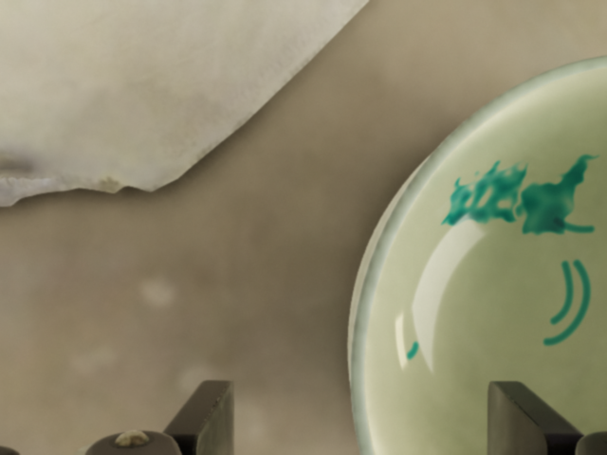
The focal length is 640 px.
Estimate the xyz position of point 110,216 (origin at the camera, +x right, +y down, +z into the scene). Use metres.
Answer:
(-0.061, -0.003, 0.206)

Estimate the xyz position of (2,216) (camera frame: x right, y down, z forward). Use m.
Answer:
(-0.093, -0.003, 0.200)

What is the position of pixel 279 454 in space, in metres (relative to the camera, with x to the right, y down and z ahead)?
(-0.008, 0.078, 0.219)

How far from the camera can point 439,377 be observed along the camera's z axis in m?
0.216

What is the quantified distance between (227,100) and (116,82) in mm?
34

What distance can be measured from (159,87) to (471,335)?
0.133 metres

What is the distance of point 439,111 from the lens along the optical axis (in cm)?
22.3

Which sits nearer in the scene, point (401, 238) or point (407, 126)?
point (401, 238)

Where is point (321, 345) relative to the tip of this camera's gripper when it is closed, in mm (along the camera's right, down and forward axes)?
(-5, -1, 89)

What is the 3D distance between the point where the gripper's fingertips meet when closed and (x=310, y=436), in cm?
9.6

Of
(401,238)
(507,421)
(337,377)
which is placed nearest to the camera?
(507,421)

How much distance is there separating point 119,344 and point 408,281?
0.096m

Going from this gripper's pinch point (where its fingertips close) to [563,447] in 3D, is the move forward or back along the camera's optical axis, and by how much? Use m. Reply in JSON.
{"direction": "back", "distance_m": 0.041}

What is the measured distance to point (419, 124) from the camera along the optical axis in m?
0.222

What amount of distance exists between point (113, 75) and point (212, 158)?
0.039 m

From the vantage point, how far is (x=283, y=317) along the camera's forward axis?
0.217 metres

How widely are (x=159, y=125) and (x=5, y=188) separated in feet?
0.161

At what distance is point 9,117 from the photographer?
18.9cm

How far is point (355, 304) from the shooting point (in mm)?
157

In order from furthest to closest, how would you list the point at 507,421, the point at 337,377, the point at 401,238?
1. the point at 337,377
2. the point at 401,238
3. the point at 507,421

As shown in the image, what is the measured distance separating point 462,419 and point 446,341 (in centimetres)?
2.7

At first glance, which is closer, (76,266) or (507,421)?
(507,421)

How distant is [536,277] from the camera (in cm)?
22.5

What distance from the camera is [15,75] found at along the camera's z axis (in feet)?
0.618

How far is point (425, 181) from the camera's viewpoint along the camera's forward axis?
0.144 metres

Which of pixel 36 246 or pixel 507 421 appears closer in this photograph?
pixel 507 421

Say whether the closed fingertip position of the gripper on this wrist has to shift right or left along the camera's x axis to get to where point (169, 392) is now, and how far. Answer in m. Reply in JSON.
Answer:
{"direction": "left", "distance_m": 0.055}
